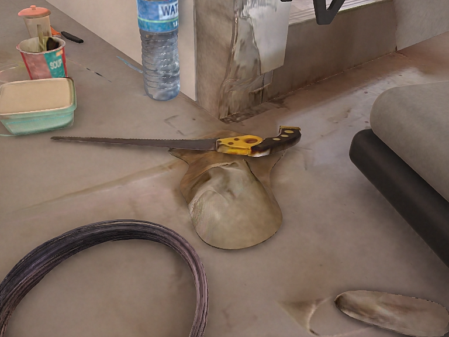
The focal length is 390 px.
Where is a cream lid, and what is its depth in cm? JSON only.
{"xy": [45, 98], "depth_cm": 83.7}
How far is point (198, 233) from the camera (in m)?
0.607
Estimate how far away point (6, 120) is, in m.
0.782
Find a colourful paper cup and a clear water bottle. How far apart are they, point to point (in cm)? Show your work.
Colourful paper cup: pixel (48, 62), depth ≈ 92.2 cm
Clear water bottle: pixel (156, 35), depth ≈ 84.6 cm
Difference in the image plane ≈ 26.9 cm
Depth difference = 92.2 − 84.6 = 7.6 cm
Distance = √(difference in the image plane² + depth difference²) = √(26.9² + 7.6²) = 28.0 cm
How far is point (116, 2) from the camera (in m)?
1.099
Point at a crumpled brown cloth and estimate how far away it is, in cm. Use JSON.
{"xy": [218, 194], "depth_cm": 61.2}
